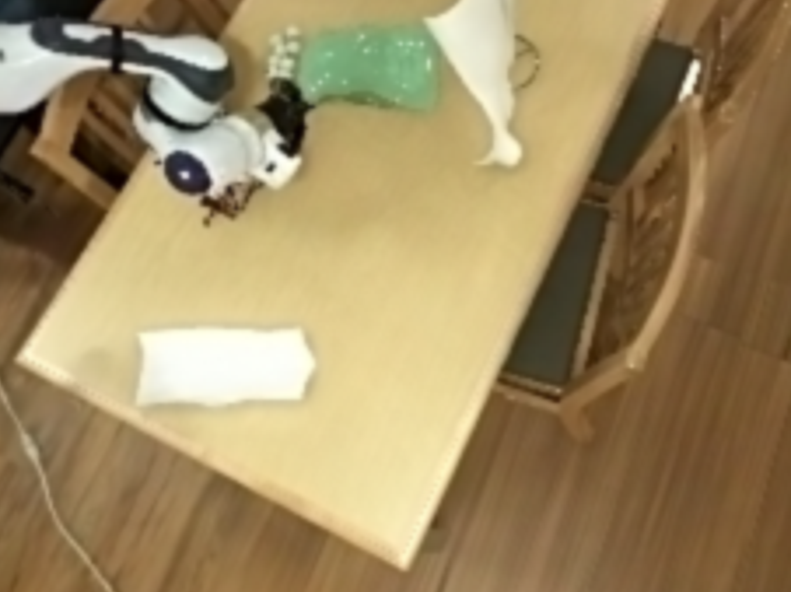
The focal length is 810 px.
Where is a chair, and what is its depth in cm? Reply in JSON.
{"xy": [540, 355], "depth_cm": 161.2}
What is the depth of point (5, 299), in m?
2.276
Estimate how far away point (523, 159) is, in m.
1.400
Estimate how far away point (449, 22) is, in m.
1.226
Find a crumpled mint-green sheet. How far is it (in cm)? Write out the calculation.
Position in the image: (327, 75)
Opposite edges: (301, 68), (436, 68)
Apparent span = 436 - 301 = 135 px
Physical span: about 23.4 cm
Distance from the camera = focal length * physical span / apparent span = 810 * 23.4 / 135 = 140.4 cm
